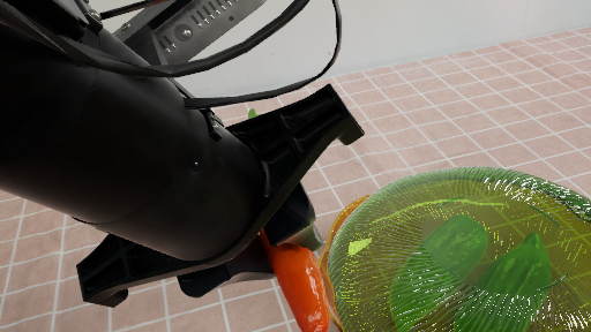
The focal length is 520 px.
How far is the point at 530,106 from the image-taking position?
67.8cm

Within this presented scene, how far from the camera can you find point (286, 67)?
0.772 meters

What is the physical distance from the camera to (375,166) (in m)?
0.590

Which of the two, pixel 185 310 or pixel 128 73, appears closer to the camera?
pixel 128 73

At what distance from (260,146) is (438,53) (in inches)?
26.75

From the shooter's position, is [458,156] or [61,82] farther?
[458,156]

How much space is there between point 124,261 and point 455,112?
54.5 cm

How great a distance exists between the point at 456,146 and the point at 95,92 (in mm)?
537

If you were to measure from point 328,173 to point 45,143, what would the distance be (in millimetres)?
469

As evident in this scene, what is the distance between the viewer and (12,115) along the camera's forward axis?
0.409ft

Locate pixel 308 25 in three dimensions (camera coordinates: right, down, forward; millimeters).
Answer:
(19, -202, 747)

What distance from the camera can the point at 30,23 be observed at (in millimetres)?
111

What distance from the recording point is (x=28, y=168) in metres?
0.135

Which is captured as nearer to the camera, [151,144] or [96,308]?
[151,144]

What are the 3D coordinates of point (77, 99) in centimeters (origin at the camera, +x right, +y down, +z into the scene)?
(-5.6, -1.7, 13.3)

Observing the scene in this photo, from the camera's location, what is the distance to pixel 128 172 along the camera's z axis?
154 mm

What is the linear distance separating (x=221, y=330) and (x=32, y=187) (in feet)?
1.018

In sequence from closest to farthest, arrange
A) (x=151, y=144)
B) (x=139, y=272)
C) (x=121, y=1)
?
1. (x=151, y=144)
2. (x=139, y=272)
3. (x=121, y=1)

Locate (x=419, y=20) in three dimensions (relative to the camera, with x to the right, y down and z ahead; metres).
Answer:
(0.190, -0.224, 0.794)

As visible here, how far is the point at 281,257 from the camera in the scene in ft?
0.873

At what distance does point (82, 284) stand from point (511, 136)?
536 mm

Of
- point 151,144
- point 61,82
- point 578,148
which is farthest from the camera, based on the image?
point 578,148

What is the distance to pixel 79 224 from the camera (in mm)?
548
